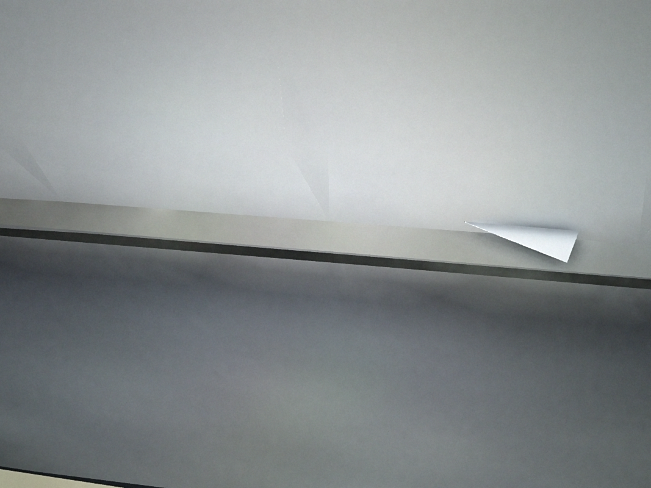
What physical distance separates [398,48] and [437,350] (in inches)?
8.22

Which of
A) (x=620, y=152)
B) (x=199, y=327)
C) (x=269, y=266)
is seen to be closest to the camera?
(x=620, y=152)

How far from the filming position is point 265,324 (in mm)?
368

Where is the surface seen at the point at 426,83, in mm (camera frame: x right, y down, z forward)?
(25, -39, 188)

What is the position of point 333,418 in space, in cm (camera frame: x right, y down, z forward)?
(0.5, 11.8, 51.6)

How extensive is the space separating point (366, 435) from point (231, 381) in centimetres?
12.4

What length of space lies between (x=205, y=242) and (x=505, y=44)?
6.15 inches

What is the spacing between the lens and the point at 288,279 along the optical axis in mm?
313

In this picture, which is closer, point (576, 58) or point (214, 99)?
point (576, 58)

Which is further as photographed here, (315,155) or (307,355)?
(307,355)

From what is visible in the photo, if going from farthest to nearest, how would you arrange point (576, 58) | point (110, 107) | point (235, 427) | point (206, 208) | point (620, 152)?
point (235, 427), point (206, 208), point (110, 107), point (620, 152), point (576, 58)

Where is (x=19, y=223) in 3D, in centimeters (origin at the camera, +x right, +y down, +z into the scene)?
(-11.1, -0.7, 28.1)

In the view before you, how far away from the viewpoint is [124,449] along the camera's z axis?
2.473 feet

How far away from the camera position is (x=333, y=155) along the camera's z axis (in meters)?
0.22

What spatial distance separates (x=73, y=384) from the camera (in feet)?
1.77

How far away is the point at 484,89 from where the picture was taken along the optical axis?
0.612ft

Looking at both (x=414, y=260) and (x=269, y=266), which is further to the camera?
(x=269, y=266)

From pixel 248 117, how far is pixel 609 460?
0.39 meters

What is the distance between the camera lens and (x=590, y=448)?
47.7cm

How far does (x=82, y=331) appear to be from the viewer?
0.42 m

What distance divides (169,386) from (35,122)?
0.985ft

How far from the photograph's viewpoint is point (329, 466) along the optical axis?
681 mm

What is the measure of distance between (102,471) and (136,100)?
0.80 metres
